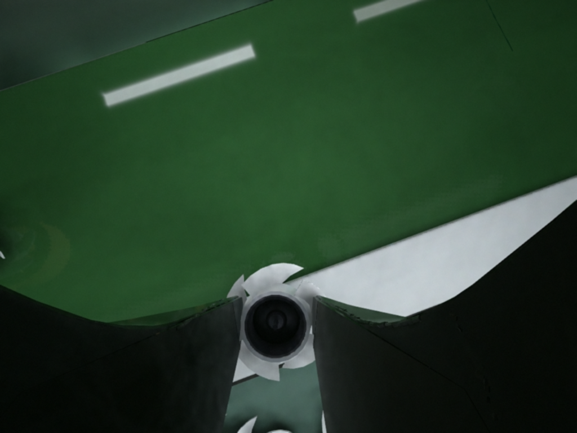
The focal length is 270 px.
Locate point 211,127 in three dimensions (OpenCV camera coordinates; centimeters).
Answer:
(-4.9, -5.7, 17.4)

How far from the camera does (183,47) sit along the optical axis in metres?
0.18

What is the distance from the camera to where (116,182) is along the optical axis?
0.560 ft

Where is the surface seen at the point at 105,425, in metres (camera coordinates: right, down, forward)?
(-0.021, 0.024, 0.031)

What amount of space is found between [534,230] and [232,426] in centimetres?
20.8

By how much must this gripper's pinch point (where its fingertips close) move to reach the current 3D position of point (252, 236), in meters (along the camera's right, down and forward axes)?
(-0.018, -0.017, 0.062)

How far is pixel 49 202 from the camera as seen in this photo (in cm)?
17.0

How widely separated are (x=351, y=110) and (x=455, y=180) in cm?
7.9

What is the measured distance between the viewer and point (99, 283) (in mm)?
164

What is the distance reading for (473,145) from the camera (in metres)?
0.17

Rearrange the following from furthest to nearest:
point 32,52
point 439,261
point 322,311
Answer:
point 32,52 > point 439,261 > point 322,311

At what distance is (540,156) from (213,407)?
223mm

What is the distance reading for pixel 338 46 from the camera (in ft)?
0.59

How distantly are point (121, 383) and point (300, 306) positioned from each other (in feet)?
0.23

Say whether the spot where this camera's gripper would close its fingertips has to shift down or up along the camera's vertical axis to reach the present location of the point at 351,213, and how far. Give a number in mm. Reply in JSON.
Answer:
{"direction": "up", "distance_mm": 31}

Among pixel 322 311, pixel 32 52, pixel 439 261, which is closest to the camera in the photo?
pixel 322 311

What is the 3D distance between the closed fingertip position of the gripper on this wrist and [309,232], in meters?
0.07

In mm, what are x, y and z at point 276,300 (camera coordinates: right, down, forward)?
(-5, 33, 105)

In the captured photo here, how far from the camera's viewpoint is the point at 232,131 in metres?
0.17

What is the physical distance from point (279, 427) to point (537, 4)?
0.31 meters

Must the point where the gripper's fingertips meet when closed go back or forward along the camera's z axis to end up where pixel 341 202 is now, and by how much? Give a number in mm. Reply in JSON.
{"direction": "forward", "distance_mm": 63}

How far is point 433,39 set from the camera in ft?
0.59

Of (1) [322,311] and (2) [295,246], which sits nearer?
(1) [322,311]

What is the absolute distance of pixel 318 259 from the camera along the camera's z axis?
165mm

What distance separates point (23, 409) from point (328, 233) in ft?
0.50
